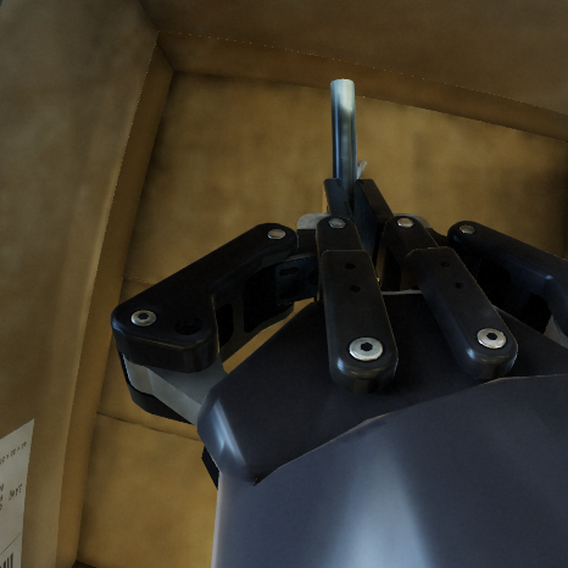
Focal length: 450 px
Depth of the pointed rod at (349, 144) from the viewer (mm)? 169 mm
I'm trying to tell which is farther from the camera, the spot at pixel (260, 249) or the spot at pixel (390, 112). The spot at pixel (390, 112)
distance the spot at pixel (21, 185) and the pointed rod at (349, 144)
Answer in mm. 128 mm
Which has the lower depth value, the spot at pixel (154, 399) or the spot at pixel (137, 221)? The spot at pixel (154, 399)
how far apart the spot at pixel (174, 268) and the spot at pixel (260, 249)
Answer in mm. 211 mm
